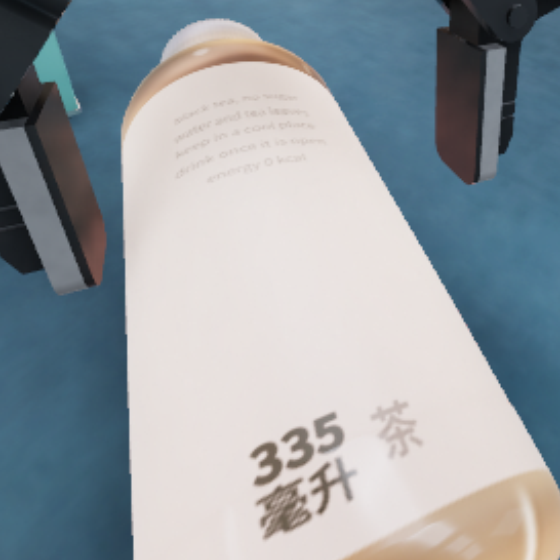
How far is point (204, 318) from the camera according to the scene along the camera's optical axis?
9.6 centimetres

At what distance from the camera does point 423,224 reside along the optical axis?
182mm

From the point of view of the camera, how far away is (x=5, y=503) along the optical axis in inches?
5.88

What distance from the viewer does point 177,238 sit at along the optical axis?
0.108 metres

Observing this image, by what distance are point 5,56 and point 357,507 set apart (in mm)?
81

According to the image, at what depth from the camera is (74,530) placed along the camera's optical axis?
14.4 cm

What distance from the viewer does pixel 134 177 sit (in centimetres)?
13.2

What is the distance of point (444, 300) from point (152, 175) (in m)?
0.070

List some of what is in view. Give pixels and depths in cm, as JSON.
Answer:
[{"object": "drink bottle", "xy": [366, 540], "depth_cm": 7.3}]

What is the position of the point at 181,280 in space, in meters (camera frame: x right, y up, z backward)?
(-0.016, 0.002, -0.102)

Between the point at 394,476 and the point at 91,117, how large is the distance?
203 millimetres

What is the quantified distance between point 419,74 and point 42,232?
19.5cm

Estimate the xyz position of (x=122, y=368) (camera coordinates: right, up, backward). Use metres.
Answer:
(-0.039, -0.019, -0.164)

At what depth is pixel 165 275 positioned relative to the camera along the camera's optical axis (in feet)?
0.347

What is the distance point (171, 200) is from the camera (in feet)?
0.376
